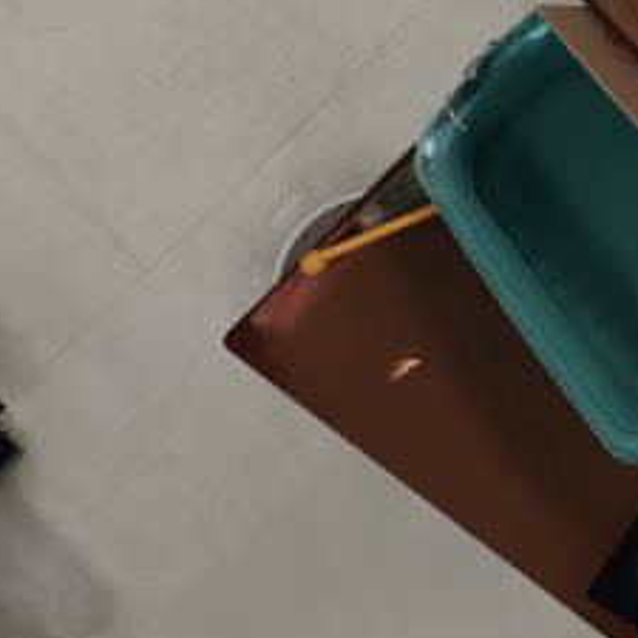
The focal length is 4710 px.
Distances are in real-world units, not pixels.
Operator: Let me check the distance from the spot at pixel <568, 253> to the spot at pixel <633, 525>.
Robot: Roughly 32 centimeters.
Operator: How far is the spot at pixel <633, 525> from where the picture was taken?
Robot: Roughly 447 centimeters.
Operator: depth from camera for the spot at pixel <489, 100>
Robot: Roughly 460 centimeters.
Operator: Give the depth of the spot at pixel <568, 253> relative to the camera.
Robot: Roughly 464 centimeters.
Operator: From this vantage point, how far off is the spot at pixel <574, 191>?
Robot: Roughly 465 centimeters.
Operator: Estimate the distance from the camera to the spot at pixel <548, 364>.
Robot: Roughly 448 centimeters.
Operator: Checking: how far is the spot at pixel <494, 267> from my camera right now?
Robot: Roughly 451 centimeters.
